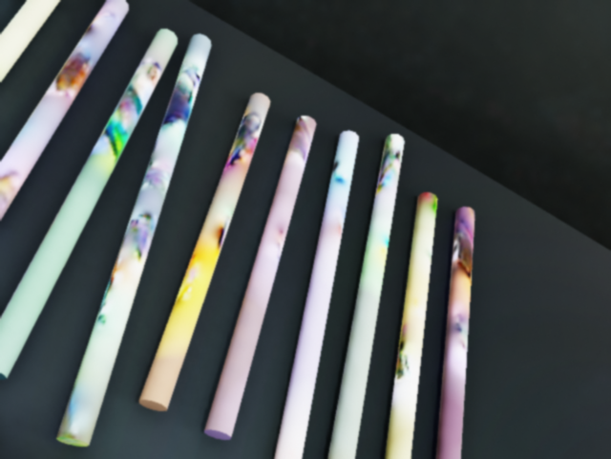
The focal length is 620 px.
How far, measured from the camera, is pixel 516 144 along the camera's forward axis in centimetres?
26.9

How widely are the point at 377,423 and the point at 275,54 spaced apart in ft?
0.47

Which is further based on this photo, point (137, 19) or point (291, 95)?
point (291, 95)

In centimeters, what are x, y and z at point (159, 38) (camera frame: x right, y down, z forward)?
(-4.9, -6.4, 20.7)

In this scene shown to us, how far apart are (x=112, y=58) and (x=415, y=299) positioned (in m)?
0.13

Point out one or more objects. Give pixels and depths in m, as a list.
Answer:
- pencil (37, 292): 0.152 m

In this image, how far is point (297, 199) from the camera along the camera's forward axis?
21.5cm

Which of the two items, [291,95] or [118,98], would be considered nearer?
[118,98]

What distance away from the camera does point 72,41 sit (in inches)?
7.79

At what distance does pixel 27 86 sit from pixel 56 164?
2.7 centimetres

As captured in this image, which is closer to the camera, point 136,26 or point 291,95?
point 136,26

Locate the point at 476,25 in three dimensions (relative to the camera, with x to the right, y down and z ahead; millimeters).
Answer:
(67, -80, 242)

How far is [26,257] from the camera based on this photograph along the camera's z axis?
162 millimetres

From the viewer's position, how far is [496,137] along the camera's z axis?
0.27 m

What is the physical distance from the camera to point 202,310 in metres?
0.18

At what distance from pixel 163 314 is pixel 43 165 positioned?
0.05 meters

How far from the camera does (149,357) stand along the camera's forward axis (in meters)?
0.17

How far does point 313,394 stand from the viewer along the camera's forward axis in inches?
7.31
